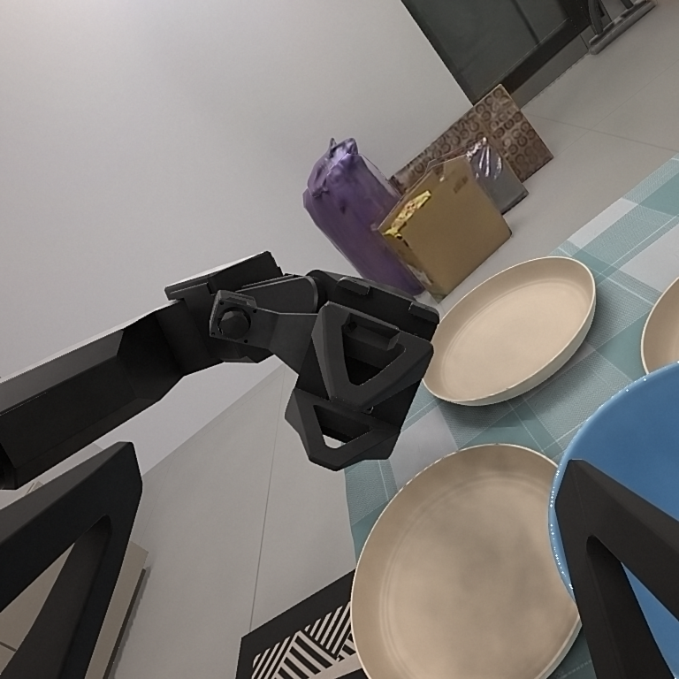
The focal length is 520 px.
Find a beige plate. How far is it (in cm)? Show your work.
Pixel: (534, 326)
Edge pixels: (427, 389), (594, 277)
Size in the image = √((594 - 427)² + (389 - 277)²) = 201 px
True size ≈ 19.8 cm
Depth = focal length · true size / size in the image = 520 · 19.8 / 201 = 51.2 cm
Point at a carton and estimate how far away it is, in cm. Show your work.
Pixel: (435, 214)
Edge pixels: (403, 261), (488, 191)
Size in the image = √((488 - 403)² + (261 - 191)²) = 110 px
True size ≈ 34.4 cm
Depth = focal length · true size / size in the image = 520 · 34.4 / 110 = 162.6 cm
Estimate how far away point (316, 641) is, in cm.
106.6
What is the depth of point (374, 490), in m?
0.542
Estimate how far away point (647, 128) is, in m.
1.577
